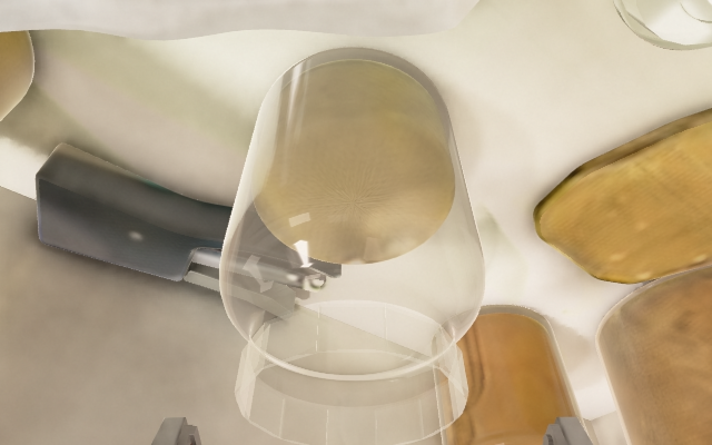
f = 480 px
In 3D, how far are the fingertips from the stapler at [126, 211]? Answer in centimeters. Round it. 14 centimeters
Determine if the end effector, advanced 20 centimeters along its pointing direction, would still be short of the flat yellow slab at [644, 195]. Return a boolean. False
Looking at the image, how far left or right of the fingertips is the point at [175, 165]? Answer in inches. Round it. Left by 3 inches
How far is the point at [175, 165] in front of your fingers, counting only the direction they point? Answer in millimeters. 121 millimeters
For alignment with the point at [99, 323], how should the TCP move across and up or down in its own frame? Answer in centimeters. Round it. Left by 12 centimeters, then down by 4 centimeters
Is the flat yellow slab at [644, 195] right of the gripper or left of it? Right
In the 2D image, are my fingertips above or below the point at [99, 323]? Below
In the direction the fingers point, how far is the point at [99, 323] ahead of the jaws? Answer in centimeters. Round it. 8 centimeters
